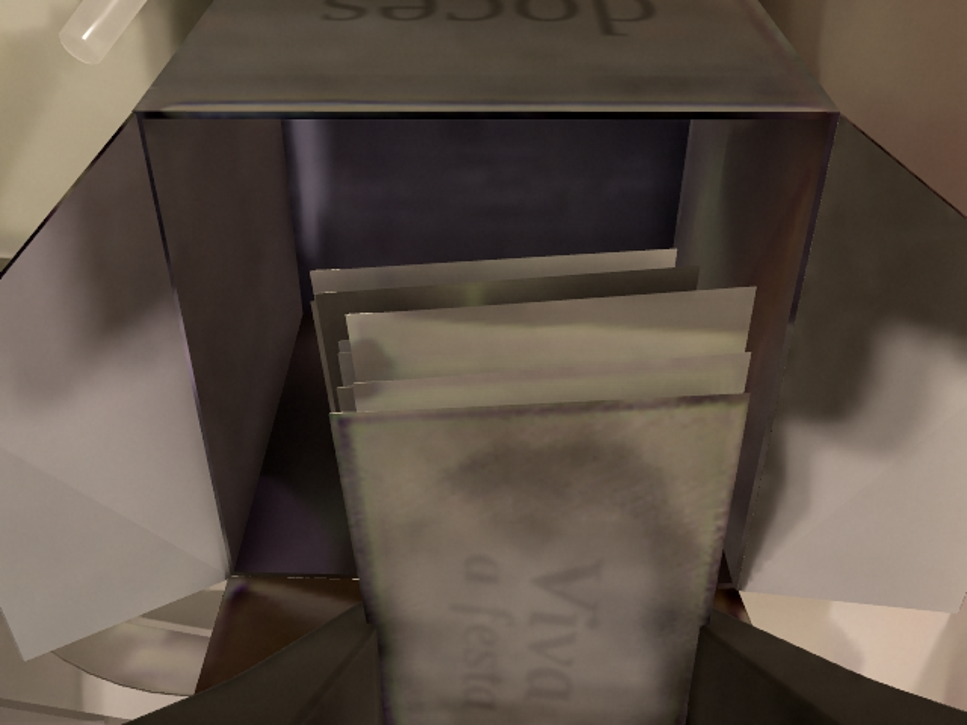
Q1. Is the glue stick left or right of the robot hand?
[a] left
[b] right
A1. a

Q2. Suppose you drive the end effector forward by 4 cm. Would you still come up short of the glue stick?
[a] Yes
[b] No
A2. a

Q3. Compute the up-down displacement of the glue stick from the gripper's pointing axis in the gripper's own frame.
[a] down: 6.0 cm
[b] up: 6.0 cm
A3. b

